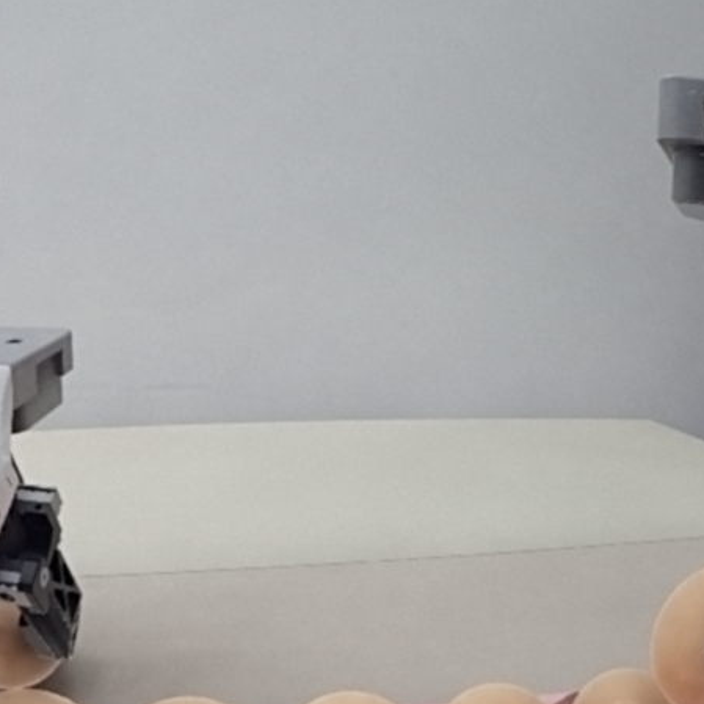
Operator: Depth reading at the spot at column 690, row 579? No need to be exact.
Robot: 17 cm.
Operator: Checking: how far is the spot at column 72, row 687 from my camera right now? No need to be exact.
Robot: 27 cm.
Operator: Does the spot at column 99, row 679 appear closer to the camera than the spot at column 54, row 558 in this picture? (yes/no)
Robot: No.
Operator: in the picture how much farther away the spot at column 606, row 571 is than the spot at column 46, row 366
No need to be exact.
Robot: 17 cm.
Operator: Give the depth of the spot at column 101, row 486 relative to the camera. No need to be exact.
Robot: 54 cm.
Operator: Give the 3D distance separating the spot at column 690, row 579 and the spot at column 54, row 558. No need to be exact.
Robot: 19 cm.
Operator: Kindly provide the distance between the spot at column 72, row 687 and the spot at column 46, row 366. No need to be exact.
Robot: 13 cm.
